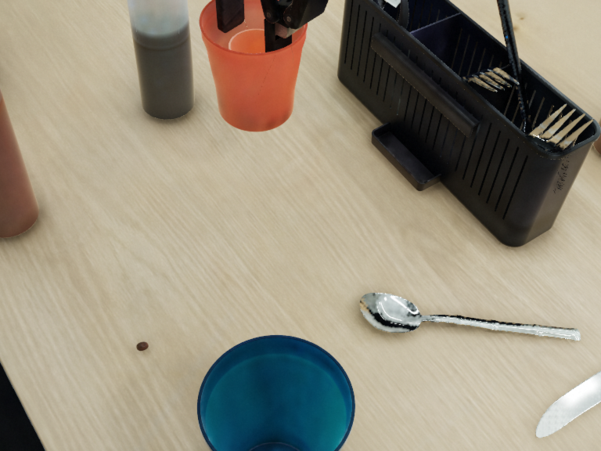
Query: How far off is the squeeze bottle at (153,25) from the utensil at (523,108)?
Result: 30.3 cm
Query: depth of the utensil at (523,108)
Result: 65.0 cm
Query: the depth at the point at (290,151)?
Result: 73.2 cm
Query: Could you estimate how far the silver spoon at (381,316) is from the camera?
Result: 62.3 cm
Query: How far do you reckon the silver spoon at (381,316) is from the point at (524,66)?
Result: 22.8 cm
